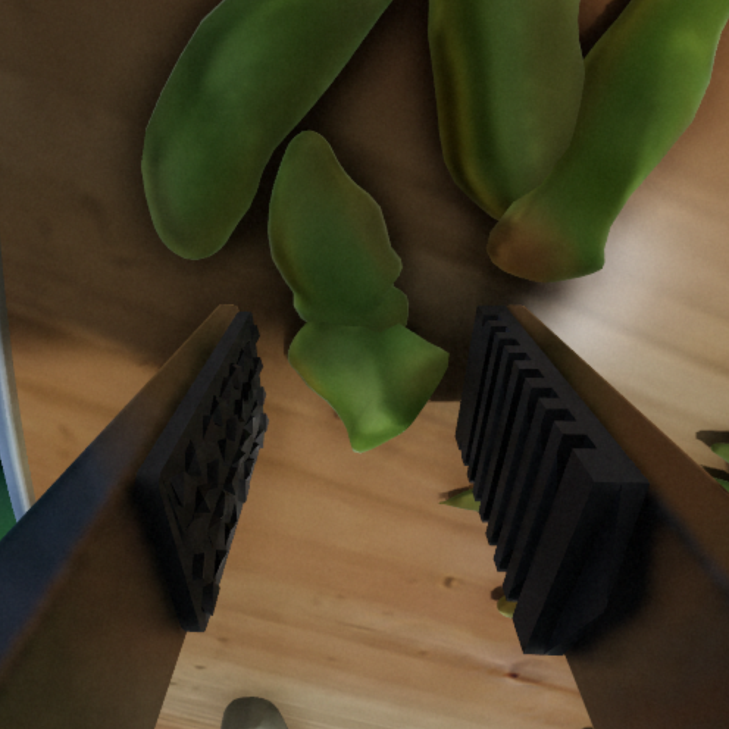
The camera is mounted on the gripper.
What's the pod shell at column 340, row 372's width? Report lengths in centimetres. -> 2.0
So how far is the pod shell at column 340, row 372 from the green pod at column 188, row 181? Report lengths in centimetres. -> 3.6
